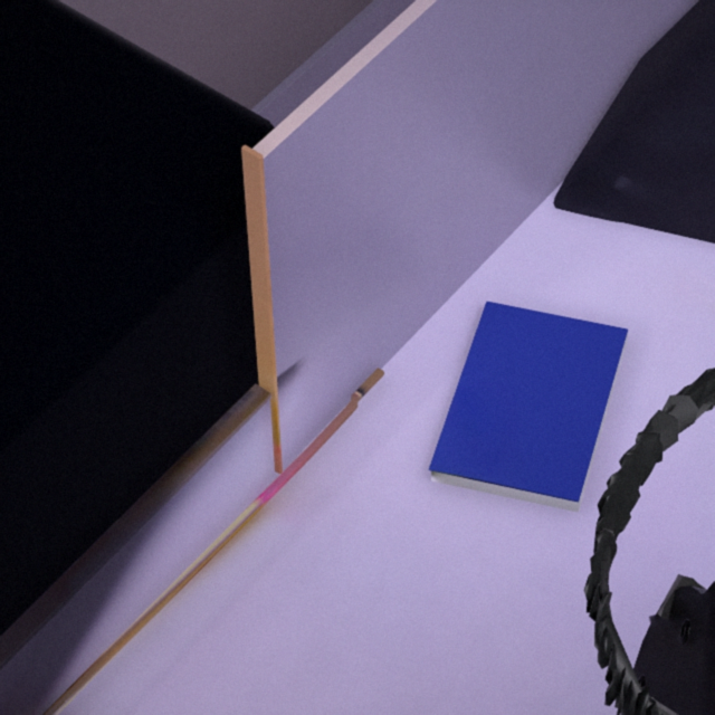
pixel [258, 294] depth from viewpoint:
75 centimeters.
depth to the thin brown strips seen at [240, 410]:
79 centimeters.
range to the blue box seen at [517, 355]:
87 centimeters.
